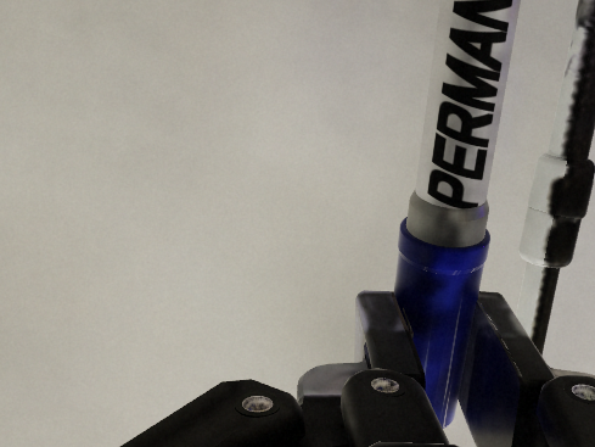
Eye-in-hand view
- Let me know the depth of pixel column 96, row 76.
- ~551 millimeters
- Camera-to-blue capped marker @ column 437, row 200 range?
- ~152 millimeters
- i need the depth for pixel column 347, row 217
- ~668 millimeters
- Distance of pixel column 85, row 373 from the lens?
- ~609 millimeters
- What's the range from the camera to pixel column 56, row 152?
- ~554 millimeters
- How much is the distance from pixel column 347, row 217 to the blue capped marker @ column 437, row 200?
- ~517 millimeters
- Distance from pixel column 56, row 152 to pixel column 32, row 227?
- ~50 millimeters
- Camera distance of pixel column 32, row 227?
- ~561 millimeters
